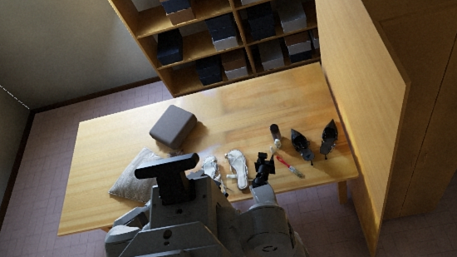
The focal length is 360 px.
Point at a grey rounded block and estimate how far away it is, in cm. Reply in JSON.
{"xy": [169, 125], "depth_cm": 222.0}
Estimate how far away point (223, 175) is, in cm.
200.8
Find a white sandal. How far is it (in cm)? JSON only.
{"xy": [241, 178], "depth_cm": 194.8}
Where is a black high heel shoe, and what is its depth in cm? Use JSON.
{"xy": [327, 134], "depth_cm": 197.4}
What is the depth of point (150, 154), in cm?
216.6
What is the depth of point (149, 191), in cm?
201.8
